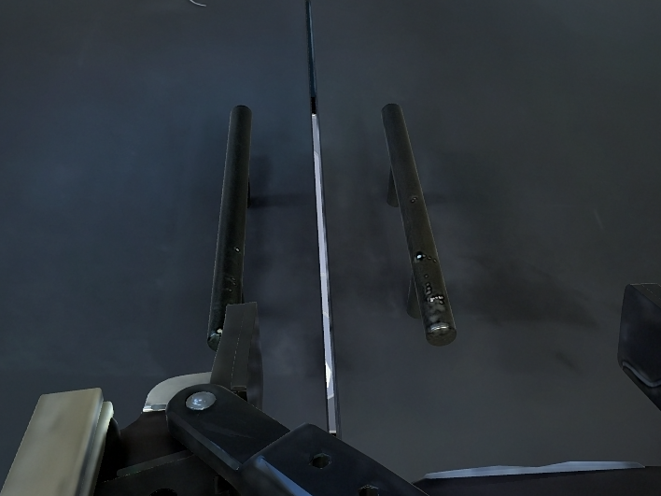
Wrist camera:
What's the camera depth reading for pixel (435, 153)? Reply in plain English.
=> 38.5 centimeters or so.
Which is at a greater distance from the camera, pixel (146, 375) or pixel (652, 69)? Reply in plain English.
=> The more distant is pixel (652, 69).
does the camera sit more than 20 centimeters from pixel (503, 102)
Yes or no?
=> yes
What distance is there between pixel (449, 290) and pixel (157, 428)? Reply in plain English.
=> Roughly 20.8 centimeters.
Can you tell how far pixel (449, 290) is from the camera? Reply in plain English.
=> Approximately 30.6 centimeters.
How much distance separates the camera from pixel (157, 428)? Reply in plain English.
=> 11.5 centimeters.
